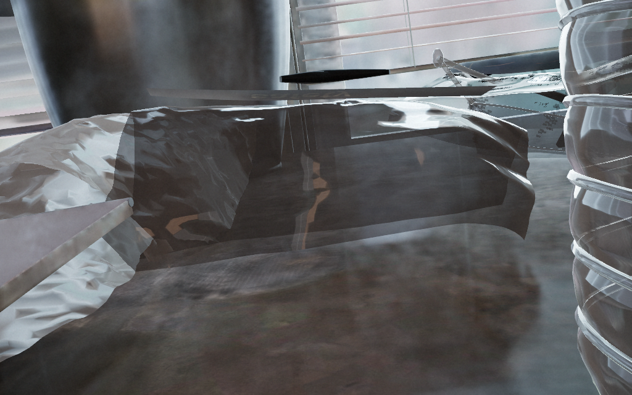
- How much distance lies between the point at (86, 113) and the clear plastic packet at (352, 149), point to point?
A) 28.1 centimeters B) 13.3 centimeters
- A
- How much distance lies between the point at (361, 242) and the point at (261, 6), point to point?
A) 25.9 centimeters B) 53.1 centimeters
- A
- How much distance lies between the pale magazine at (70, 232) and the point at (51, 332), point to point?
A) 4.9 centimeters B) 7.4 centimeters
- A
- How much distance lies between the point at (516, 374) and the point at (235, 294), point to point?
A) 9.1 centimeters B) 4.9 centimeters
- A
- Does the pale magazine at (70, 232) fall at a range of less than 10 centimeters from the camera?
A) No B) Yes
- A
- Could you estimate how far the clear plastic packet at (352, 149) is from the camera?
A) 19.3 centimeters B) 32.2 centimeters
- A
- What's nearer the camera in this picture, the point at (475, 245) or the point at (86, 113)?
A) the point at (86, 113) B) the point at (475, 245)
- B
